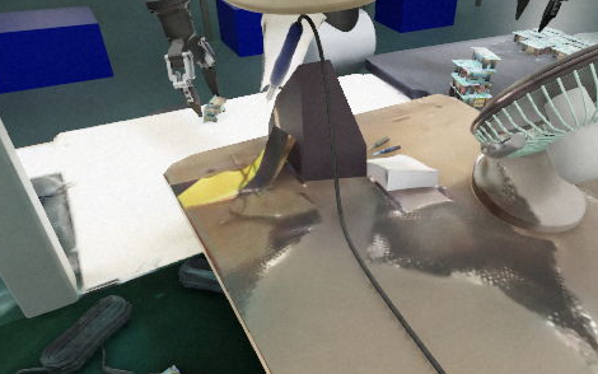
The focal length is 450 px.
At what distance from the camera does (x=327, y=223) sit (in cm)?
48.6

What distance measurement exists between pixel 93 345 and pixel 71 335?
0.023 m

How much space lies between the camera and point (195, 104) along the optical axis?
82.1cm

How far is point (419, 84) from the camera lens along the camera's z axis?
0.940 metres

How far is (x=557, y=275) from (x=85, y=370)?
46.5 centimetres

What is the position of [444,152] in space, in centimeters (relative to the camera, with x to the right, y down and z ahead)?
(20.2, -4.9, 59.6)

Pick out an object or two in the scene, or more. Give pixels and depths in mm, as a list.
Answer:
- soldering iron (289, 38): 547 mm
- small grey fan (540, 102): 405 mm

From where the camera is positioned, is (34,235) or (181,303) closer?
(34,235)

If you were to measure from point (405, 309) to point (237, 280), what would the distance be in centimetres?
15.6

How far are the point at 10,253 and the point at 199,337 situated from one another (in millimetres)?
191

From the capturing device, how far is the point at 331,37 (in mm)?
1061

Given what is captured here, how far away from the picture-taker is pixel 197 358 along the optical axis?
0.464 m

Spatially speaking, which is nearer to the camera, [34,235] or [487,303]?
[487,303]

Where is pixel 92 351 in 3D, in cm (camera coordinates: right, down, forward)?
(-19.7, 16.1, 47.4)

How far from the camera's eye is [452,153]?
0.593 metres

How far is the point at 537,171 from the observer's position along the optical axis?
463 mm

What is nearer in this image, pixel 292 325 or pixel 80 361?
pixel 292 325

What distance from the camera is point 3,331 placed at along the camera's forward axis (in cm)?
50.9
